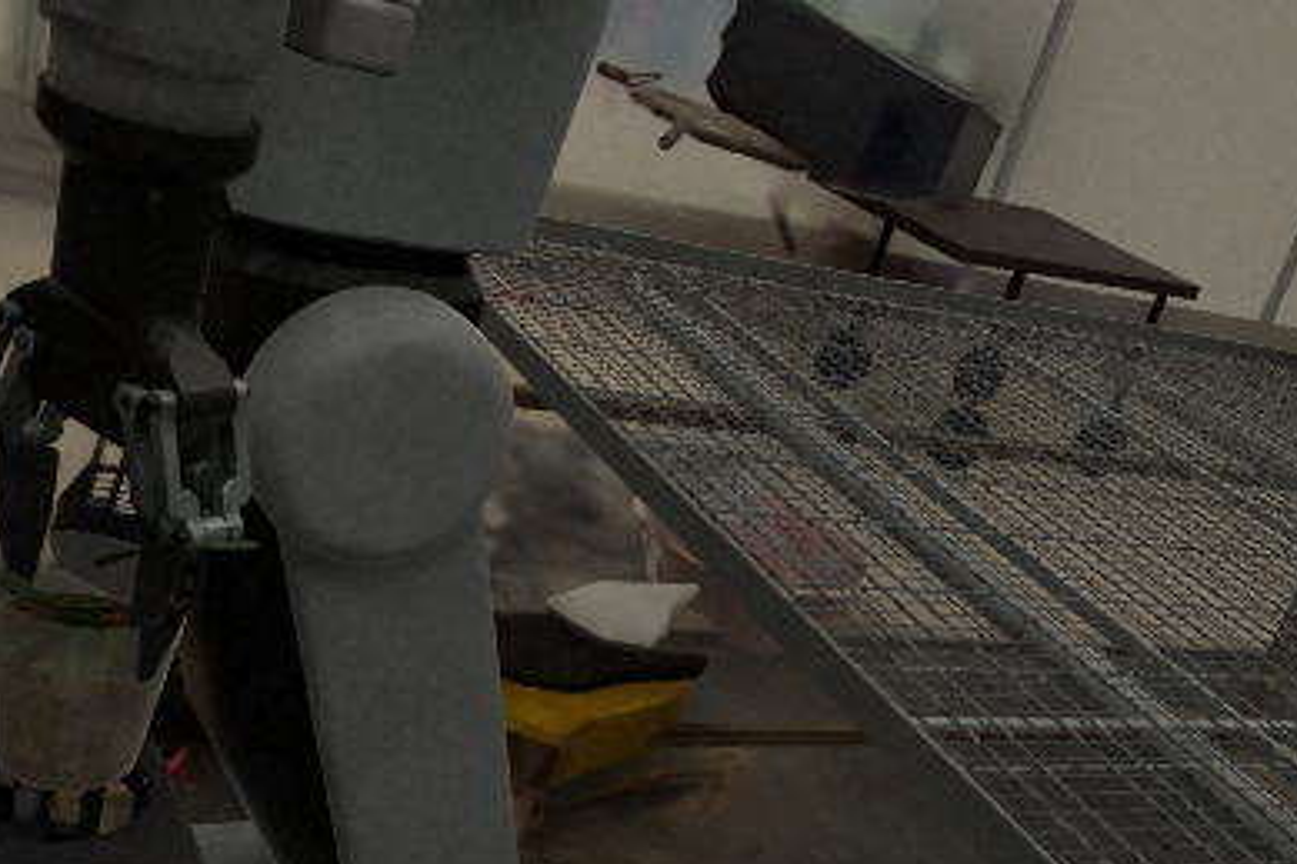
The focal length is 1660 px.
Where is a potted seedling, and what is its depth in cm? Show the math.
Position in the image: (61, 708)
Edges: (73, 530), (96, 789)
Span in the image = sqrt((96 - 73)**2 + (789 - 530)**2) = 260 px
Real span ~ 10.0 cm
Distance from the camera = focal length * real span / span in the image = 1660 * 10.0 / 260 = 63.8 cm
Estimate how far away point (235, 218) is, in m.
0.829
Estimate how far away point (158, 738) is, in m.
1.906
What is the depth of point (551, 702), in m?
2.004
